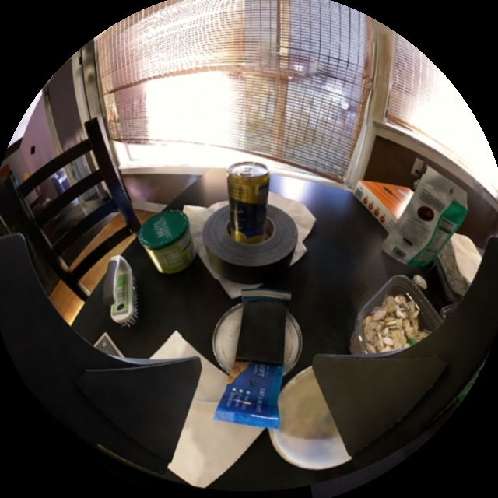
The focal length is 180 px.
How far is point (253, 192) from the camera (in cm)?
21.6
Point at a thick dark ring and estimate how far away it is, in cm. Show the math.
Location: (264, 260)
Endpoints: (204, 245), (296, 243)
Span in the image = √((296 − 204)² + (245 − 243)²) = 92 px
Physical span ≈ 13.5 cm
Distance = focal length × physical span ÷ span in the image = 180 × 13.5 ÷ 92 = 26.4 cm
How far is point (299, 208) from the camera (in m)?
0.396
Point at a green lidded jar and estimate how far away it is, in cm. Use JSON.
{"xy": [175, 257], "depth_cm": 26.0}
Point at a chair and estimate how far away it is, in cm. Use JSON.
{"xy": [103, 156], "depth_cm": 42.7}
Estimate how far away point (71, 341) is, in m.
0.020
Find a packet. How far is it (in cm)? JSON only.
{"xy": [250, 387], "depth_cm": 11.5}
